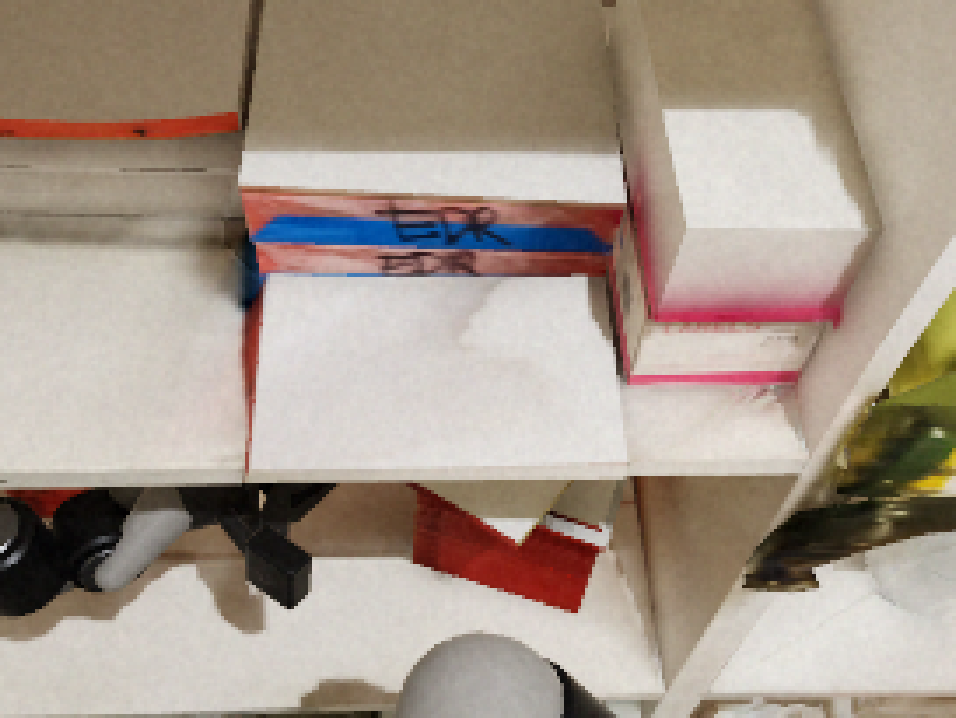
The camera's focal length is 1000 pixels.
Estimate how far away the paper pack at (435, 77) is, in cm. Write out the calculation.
Actual span: about 21.3 cm
Edges: (256, 66), (611, 88)
Apparent span = sqrt((611 - 256)^2 + (88 - 66)^2) = 356 px
Distance from the camera = focal length * actual span / apparent span = 1000 * 21.3 / 356 = 59.8 cm
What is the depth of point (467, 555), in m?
0.922
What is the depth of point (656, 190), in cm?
52.8
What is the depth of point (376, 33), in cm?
62.1
